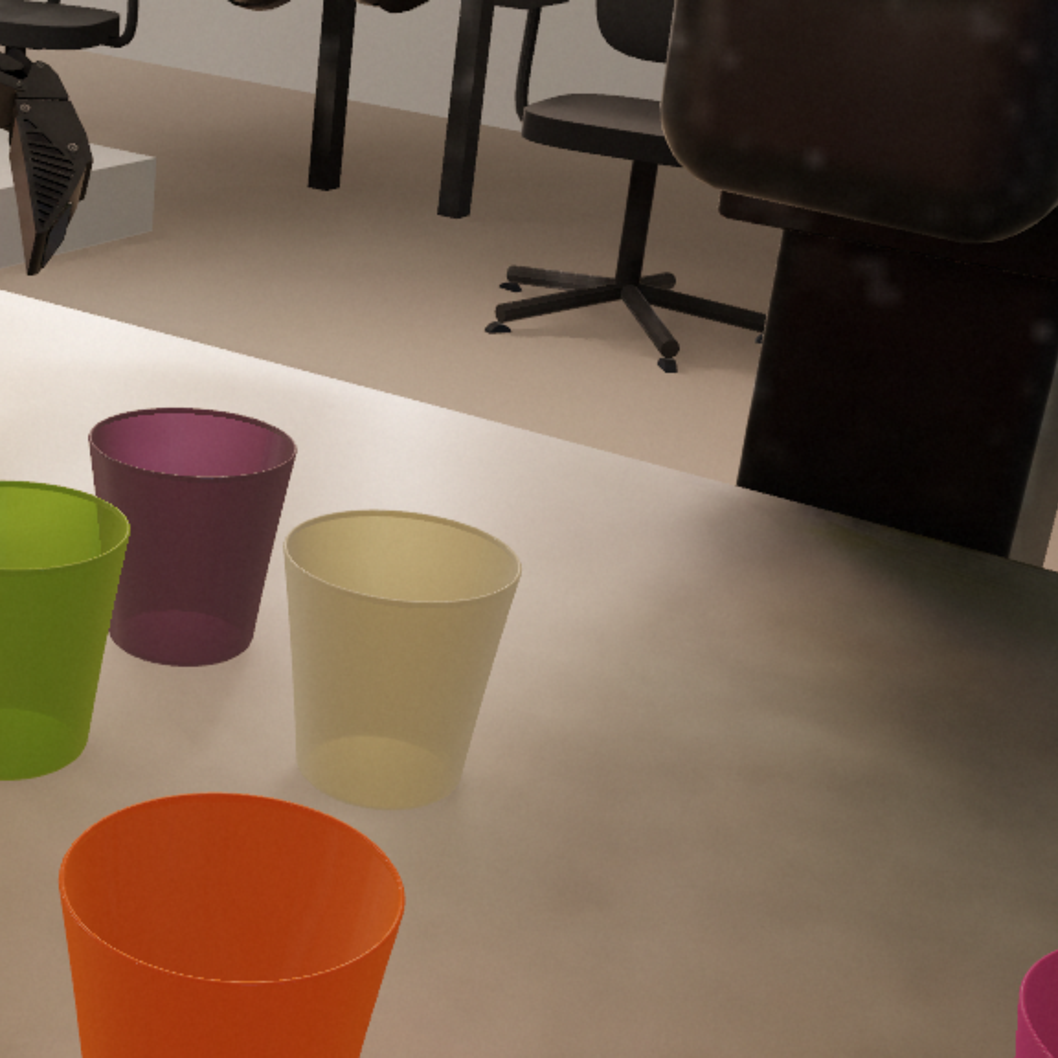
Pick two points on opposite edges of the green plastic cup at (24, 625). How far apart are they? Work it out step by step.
Physical span: about 10.7 cm
Edges: (2, 479), (47, 774)
Apparent span = sqrt((47 - 2)^2 + (774 - 479)^2) = 298 px
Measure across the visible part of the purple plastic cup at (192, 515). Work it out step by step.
Physical span: about 10.8 cm
Edges: (192, 407), (192, 666)
Apparent span = 666 - 407 = 259 px
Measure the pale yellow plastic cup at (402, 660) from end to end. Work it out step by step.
Physical span: about 10.7 cm
Edges: (402, 510), (402, 810)
Apparent span = 810 - 510 = 300 px
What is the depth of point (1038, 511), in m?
1.033
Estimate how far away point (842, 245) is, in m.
0.967
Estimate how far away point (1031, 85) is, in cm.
73.3
